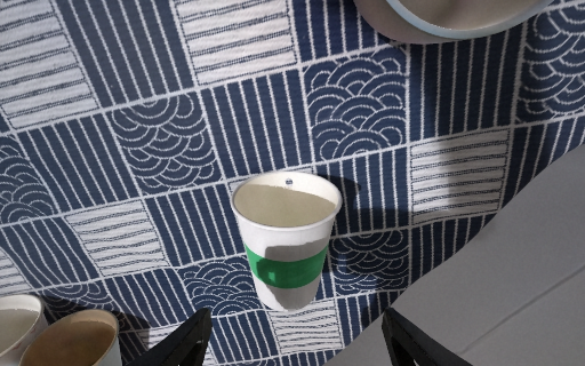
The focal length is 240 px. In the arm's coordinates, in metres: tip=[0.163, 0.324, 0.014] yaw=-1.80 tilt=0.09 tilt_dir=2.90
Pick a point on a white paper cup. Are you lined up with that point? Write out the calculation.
White paper cup: pixel (288, 272)
Where the gripper would land: (295, 269)
Error right in the image ~ -0.006 m
Error up in the image ~ -0.002 m
Image right, in the arm's axes = (cos(yaw), sin(yaw)) = (cos(-1.80), sin(-1.80)) = (-0.227, -0.974)
Image up, in the arm's axes = (-sin(yaw), cos(yaw)) = (0.974, -0.227)
Move = error right * image right + error up * image up = -0.006 * (-0.227, -0.974) + (-0.002) * (0.974, -0.227) = (-0.001, 0.006) m
Target = tip + move = (0.163, 0.324) + (-0.001, 0.006) = (0.162, 0.330) m
Distance to move = sqrt((-0.001)**2 + 0.006**2) = 0.006 m
Lined up (within 0.02 m)? 0.006 < 0.02, so yes
